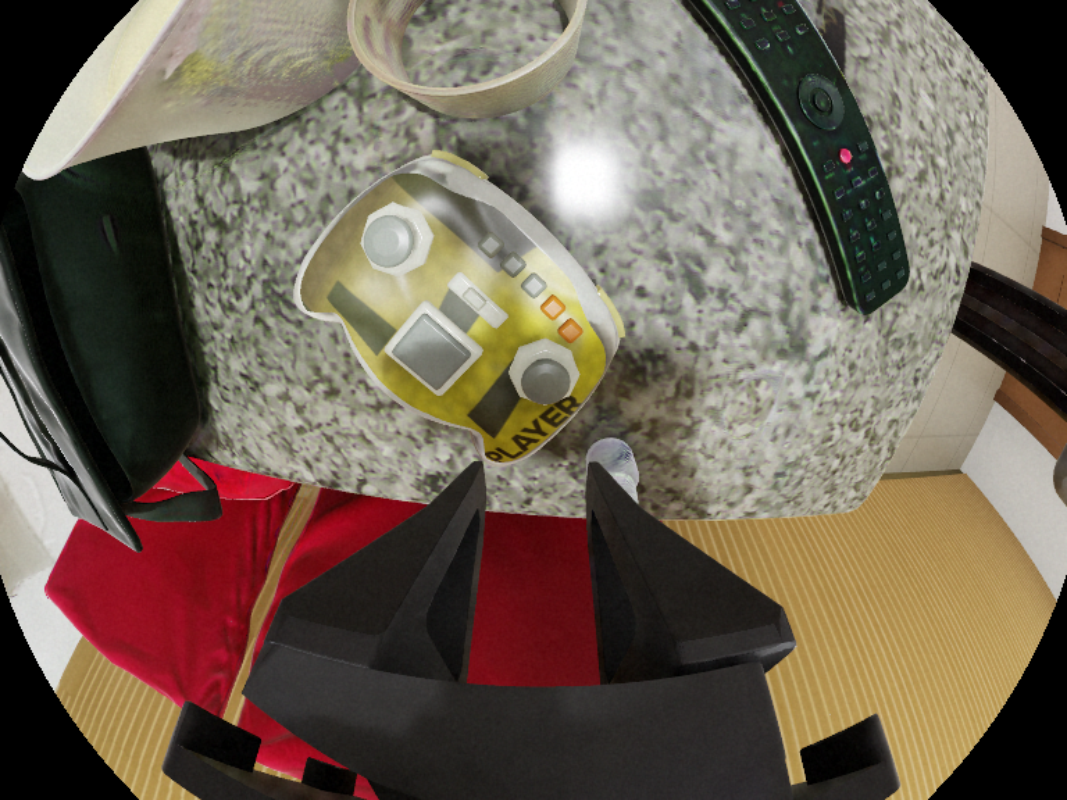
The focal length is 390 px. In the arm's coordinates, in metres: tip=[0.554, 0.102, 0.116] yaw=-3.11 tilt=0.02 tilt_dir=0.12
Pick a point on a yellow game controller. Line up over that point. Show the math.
Yellow game controller: at (429, 257)
Going straight down, the gripper lands at: (540, 399)
Offset right in the picture ≈ -0.040 m
Offset up in the picture ≈ 0.057 m
Picture right, in the arm's axes = (cos(yaw), sin(yaw)) = (cos(-3.11), sin(-3.11)) = (-1.000, -0.032)
Picture up, in the arm's axes = (-sin(yaw), cos(yaw)) = (0.032, -1.000)
Move = offset right · picture right + offset up · picture up = -0.040 · (-1.000, -0.032) + 0.057 · (0.032, -1.000) = (0.042, -0.056) m
Target = tip + move = (0.554, 0.102) + (0.042, -0.056) = (0.596, 0.046) m
Distance to move = √(0.042² + (-0.056)²) = 0.070 m
Lined up to begin with (within 0.02 m)? 0.070 ≥ 0.02, so no
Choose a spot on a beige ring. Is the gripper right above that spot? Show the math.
Beige ring: at (377, 18)
Going straight down, the gripper lands at: (540, 399)
Offset right in the picture ≈ -0.061 m
Offset up in the picture ≈ 0.162 m
Picture right, in the arm's axes = (cos(yaw), sin(yaw)) = (cos(-3.11), sin(-3.11)) = (-1.000, -0.032)
Picture up, in the arm's axes = (-sin(yaw), cos(yaw)) = (0.032, -1.000)
Move = offset right · picture right + offset up · picture up = -0.061 · (-1.000, -0.032) + 0.162 · (0.032, -1.000) = (0.066, -0.160) m
Target = tip + move = (0.554, 0.102) + (0.066, -0.160) = (0.620, -0.058) m
Distance to move = √(0.066² + (-0.160)²) = 0.173 m
Lined up (within 0.02 m)? 0.173 ≥ 0.02, so no
